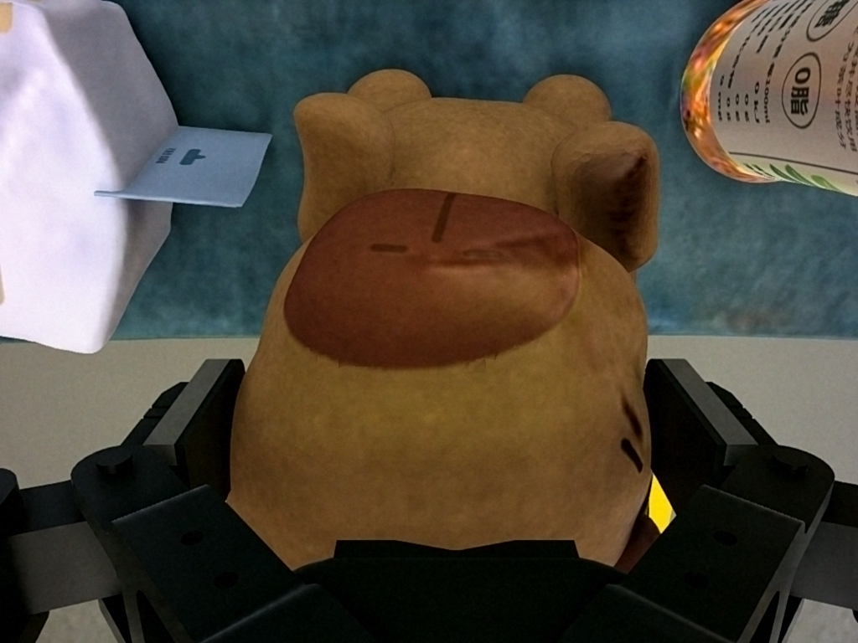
| hand-frame displacement to the point at (694, 90) | right 0.09 m / up 0.06 m / forward 0.12 m |
| TCP advance needed to reach the point at (822, 163) | 0.04 m |
| hand lateral shift for the point at (235, 283) | left 0.09 m |
| lateral and vertical gripper move to the point at (822, 163) | right 0.10 m / up 0.04 m |
| the point at (235, 283) approach depth from the jaw tips | 0.14 m |
